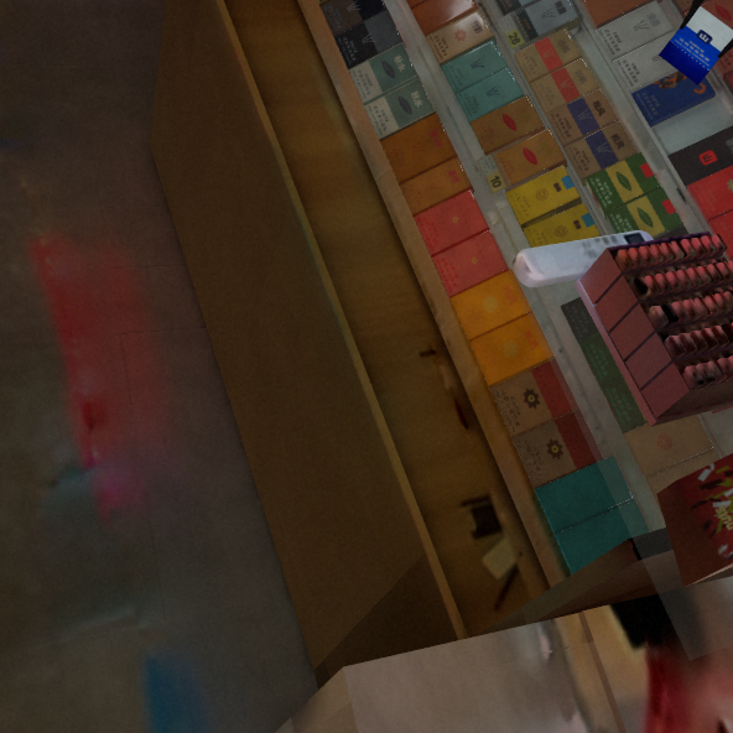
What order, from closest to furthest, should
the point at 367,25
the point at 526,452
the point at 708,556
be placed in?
the point at 708,556 < the point at 526,452 < the point at 367,25

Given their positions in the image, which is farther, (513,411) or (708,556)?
(513,411)

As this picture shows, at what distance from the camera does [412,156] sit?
125.8 centimetres

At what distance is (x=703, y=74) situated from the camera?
3.118ft

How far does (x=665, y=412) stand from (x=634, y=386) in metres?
0.033

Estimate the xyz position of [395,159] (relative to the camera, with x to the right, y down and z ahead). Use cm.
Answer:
(4.1, -28.6, 126.6)

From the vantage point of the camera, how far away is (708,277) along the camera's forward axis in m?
0.739

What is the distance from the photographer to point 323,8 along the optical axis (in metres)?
1.380

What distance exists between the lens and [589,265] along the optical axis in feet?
2.548

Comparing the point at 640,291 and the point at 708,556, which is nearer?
the point at 708,556

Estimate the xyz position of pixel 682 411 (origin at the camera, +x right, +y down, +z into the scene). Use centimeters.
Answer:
(25.4, 3.6, 73.5)

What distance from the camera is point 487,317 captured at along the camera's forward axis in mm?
1158

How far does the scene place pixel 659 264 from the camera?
29.15 inches

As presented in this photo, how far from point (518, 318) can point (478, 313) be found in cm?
5.0

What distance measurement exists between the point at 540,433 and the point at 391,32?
2.083 ft

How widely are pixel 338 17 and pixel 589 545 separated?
0.845 m

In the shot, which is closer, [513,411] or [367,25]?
[513,411]

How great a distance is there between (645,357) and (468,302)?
0.465 meters

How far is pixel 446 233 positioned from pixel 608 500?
403 mm

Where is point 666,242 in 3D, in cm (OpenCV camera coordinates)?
(25.0, -10.3, 75.9)

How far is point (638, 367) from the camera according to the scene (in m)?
0.731

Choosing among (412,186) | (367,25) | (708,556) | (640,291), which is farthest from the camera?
(367,25)

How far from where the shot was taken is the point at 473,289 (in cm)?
117.5
